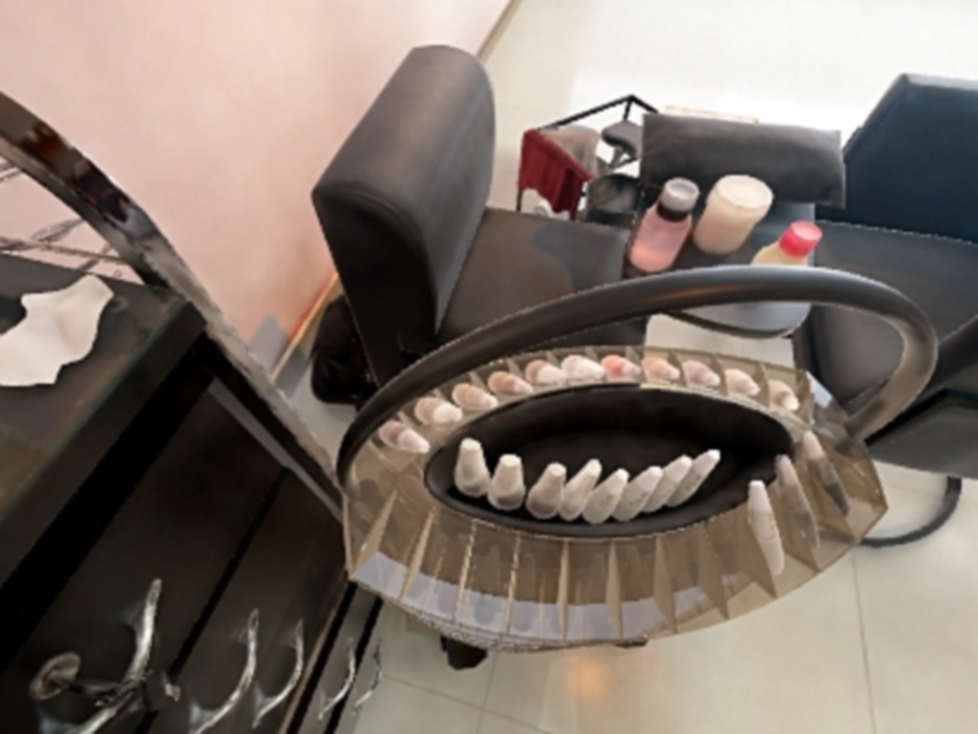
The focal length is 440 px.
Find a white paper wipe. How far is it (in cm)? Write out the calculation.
Pixel: (46, 337)
Edge pixels: (12, 385), (92, 274)
Span in the image = √((92 - 12)² + (385 - 274)²) = 137 px
Real span ≈ 7.3 cm
Distance = focal length · real span / span in the image = 440 · 7.3 / 137 = 23.4 cm
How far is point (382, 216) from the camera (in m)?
0.624
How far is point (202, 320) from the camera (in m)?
0.271
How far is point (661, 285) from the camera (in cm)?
19.5
